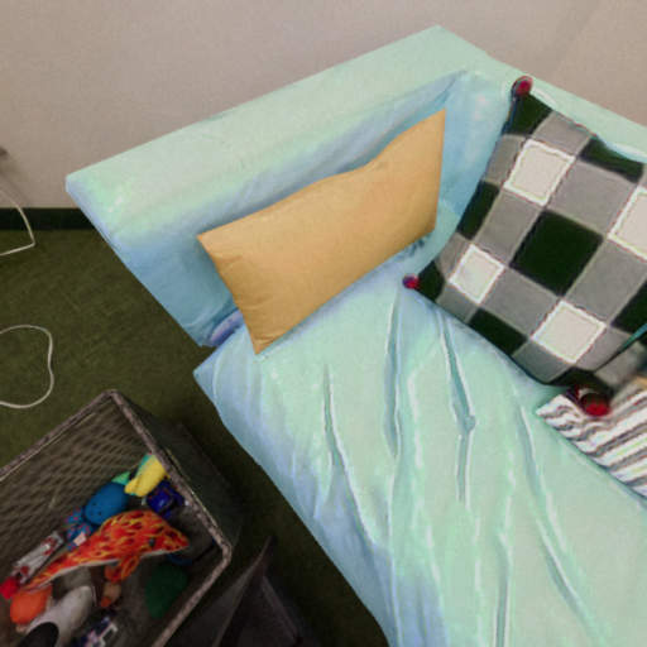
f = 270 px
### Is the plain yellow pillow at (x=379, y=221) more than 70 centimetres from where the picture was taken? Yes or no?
No

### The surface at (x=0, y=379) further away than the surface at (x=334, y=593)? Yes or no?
Yes

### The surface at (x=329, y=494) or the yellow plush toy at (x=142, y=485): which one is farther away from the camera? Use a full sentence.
Out of the surface at (x=329, y=494) and the yellow plush toy at (x=142, y=485), the one further from the camera is the yellow plush toy at (x=142, y=485).

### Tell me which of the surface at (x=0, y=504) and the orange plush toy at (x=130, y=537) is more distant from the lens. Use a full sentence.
For the surface at (x=0, y=504) versus the orange plush toy at (x=130, y=537), the deeper object is the orange plush toy at (x=130, y=537).

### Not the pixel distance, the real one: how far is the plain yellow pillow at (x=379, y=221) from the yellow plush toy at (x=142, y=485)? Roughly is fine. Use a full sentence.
As the crow flies, the plain yellow pillow at (x=379, y=221) to the yellow plush toy at (x=142, y=485) is 83 centimetres.

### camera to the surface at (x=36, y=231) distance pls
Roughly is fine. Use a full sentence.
Seen from the camera, the surface at (x=36, y=231) lies at a depth of 111 centimetres.

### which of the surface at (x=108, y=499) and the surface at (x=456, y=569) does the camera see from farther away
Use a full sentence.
Comparing the surface at (x=108, y=499) with the surface at (x=456, y=569), the object at greater depth is the surface at (x=108, y=499).

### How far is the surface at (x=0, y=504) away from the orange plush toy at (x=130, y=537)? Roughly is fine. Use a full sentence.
Taking depth into account, the surface at (x=0, y=504) and the orange plush toy at (x=130, y=537) are 24 centimetres apart.

